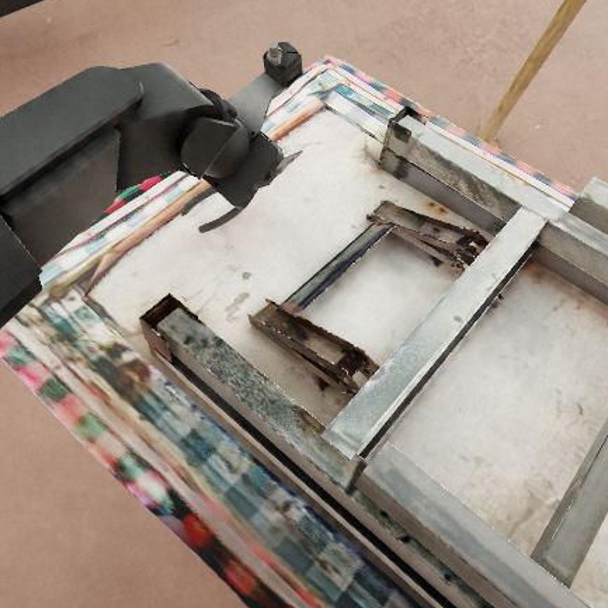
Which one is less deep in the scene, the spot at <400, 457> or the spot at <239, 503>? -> The spot at <400, 457>
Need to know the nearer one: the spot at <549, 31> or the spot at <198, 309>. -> The spot at <198, 309>
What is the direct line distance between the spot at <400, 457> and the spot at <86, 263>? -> Approx. 362mm
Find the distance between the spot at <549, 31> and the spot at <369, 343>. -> Approx. 1003mm
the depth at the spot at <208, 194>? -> Approx. 574mm
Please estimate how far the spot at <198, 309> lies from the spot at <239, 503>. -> Approx. 188mm
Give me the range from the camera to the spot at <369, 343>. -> Approx. 535mm
